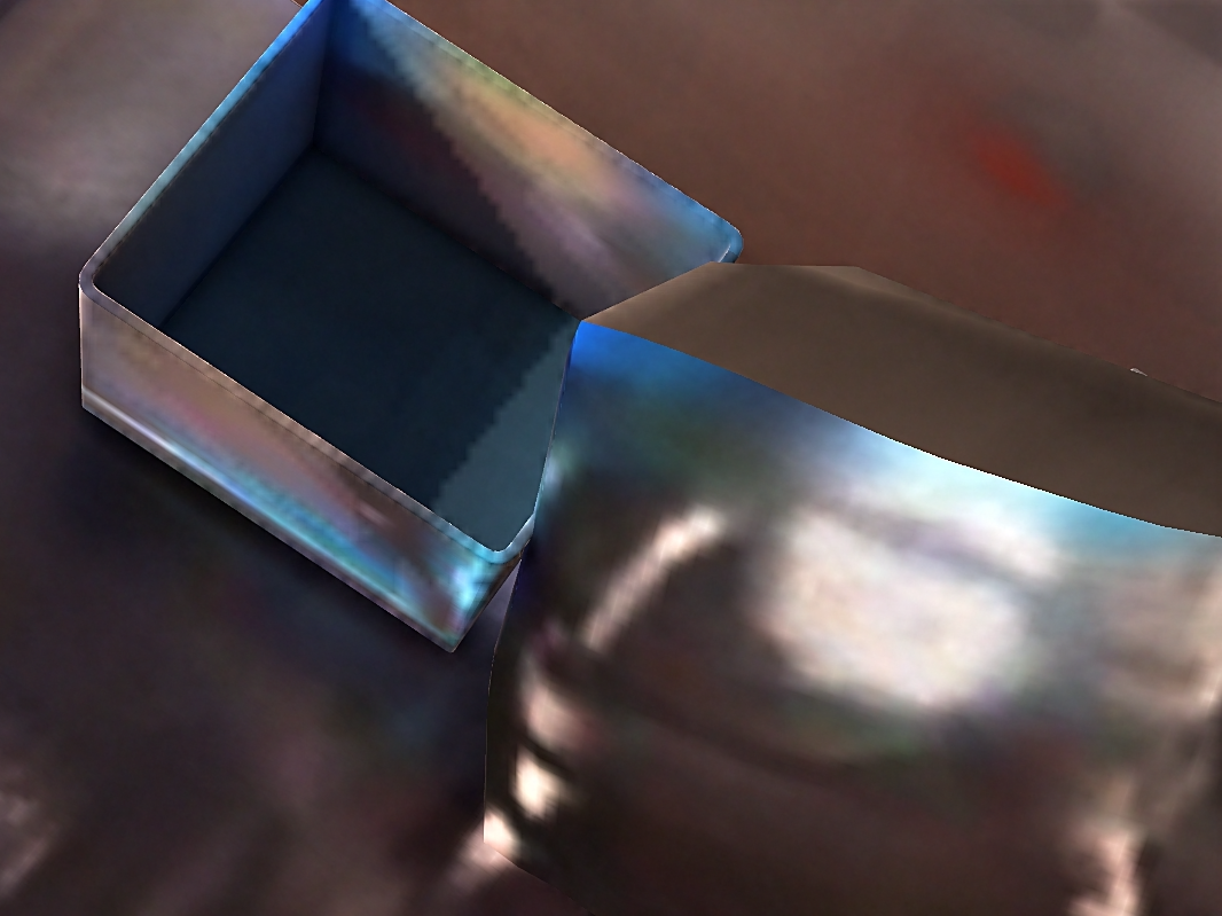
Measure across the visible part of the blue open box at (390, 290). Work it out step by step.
Real span ≈ 21.5 cm
Endpoints: (241, 513), (525, 91)
Span in pixels = sqrt((525 - 241)^2 + (513 - 91)^2) = 509 px
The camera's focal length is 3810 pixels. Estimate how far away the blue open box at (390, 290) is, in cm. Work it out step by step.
Depth = focal length * real span / span in pixels = 3810 * 21.5 / 509 = 160.9 cm
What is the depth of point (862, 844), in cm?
153.7
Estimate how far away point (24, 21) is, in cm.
170.7
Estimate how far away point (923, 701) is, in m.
1.505
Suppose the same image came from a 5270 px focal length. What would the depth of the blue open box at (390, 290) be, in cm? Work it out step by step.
Depth = focal length * real span / span in pixels = 5270 * 21.5 / 509 = 222.6 cm
